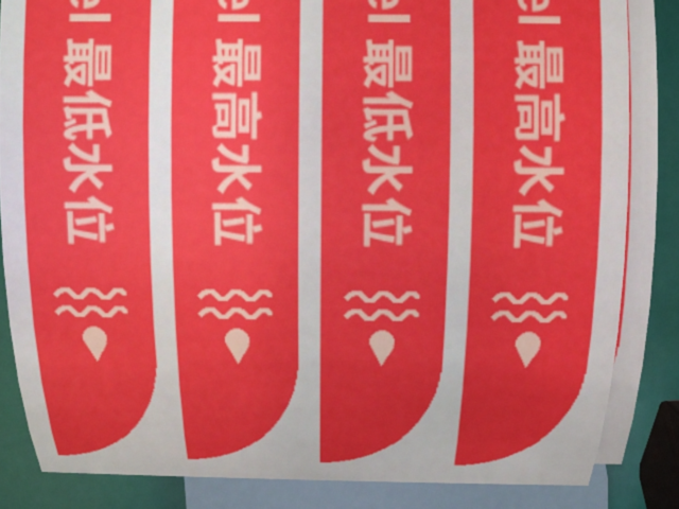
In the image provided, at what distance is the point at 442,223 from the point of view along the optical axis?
10.0cm

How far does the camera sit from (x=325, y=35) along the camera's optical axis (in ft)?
0.326

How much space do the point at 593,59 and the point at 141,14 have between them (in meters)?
0.056

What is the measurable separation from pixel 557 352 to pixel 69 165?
66mm

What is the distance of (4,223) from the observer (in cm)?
10.0

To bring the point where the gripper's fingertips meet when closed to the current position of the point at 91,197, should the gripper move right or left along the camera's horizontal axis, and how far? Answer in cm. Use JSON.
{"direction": "left", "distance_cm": 2.2}

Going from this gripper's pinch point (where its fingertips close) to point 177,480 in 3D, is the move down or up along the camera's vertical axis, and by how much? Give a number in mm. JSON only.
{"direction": "down", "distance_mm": 59}

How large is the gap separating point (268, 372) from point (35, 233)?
3.5 cm

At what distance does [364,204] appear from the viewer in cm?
9.9

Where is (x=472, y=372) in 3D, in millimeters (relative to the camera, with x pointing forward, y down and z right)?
(105, 15, 17)

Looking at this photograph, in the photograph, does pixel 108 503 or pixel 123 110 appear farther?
pixel 108 503

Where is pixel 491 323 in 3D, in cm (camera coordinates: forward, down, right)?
(10.3, 0.9, 1.9)

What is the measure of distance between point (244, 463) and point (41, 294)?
0.036 meters

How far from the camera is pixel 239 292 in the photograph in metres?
0.101

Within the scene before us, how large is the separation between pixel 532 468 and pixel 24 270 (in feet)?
0.239

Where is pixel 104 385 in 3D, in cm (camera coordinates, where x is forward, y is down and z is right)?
(10.6, 1.7, -3.1)

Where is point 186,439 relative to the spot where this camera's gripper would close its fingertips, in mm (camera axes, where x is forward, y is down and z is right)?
(4, 2, -12)

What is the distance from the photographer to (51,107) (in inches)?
3.89

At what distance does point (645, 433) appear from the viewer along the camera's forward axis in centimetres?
29.3

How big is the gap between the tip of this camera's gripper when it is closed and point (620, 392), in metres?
0.046

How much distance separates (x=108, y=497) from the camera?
0.294m

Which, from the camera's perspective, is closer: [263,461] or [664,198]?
[263,461]

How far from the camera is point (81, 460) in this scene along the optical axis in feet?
0.372

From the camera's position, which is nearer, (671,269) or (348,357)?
(348,357)
